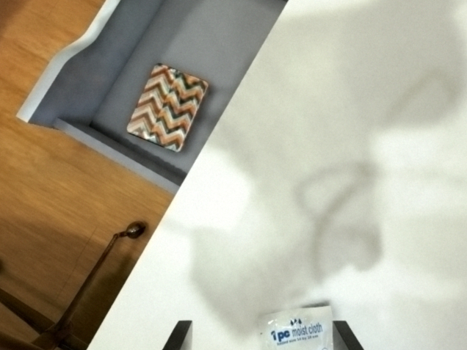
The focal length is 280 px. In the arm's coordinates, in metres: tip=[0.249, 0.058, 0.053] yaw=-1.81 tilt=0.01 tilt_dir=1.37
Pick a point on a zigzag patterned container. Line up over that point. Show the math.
Zigzag patterned container: pixel (179, 105)
Spot straight below the gripper: (262, 277)
Gap right in the picture ≈ -0.111 m
Gap up in the picture ≈ 0.176 m
Picture right, in the arm's axes = (cos(yaw), sin(yaw)) = (cos(-1.81), sin(-1.81)) = (-0.237, -0.972)
Picture up, in the arm's axes = (-sin(yaw), cos(yaw)) = (0.972, -0.237)
Move = gap right × picture right + gap up × picture up = -0.111 × (-0.237, -0.972) + 0.176 × (0.972, -0.237) = (0.197, 0.066) m
New position = tip + move = (0.249, 0.058) + (0.197, 0.066) = (0.446, 0.124) m
Length of the move = √(0.197² + 0.066²) = 0.208 m
Lined up to begin with (within 0.02 m)? 0.208 ≥ 0.02, so no
